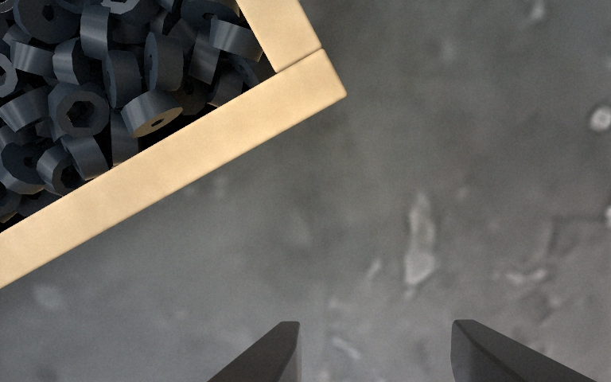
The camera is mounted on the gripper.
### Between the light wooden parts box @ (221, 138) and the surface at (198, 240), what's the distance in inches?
4.1

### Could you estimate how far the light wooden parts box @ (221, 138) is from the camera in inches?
4.1

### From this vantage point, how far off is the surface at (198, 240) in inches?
7.9

